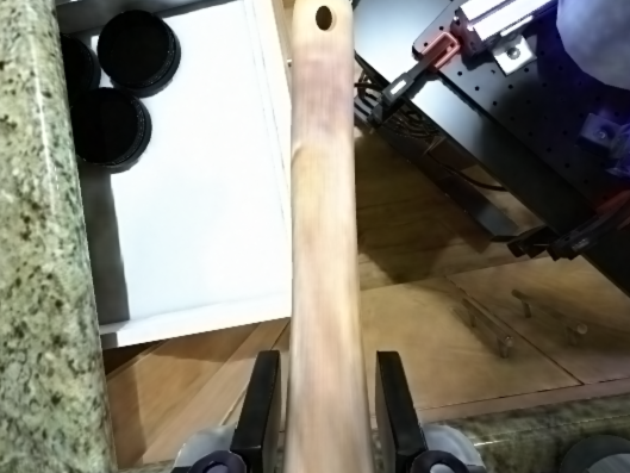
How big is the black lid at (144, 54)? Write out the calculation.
True size ≈ 10.1 cm
Endpoints: (104, 27), (173, 73)
Apparent size = √((173 - 104)² + (73 - 27)²) = 83 px
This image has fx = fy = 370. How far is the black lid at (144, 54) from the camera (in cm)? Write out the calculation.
Depth = focal length · true size / apparent size = 370 · 10.1 / 83 = 45.0 cm
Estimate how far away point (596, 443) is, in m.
0.264
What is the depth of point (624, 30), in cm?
30.3
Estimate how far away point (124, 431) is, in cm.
39.3
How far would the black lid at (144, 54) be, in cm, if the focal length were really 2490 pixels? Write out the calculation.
Depth = focal length · true size / apparent size = 2490 · 10.1 / 83 = 303.0 cm
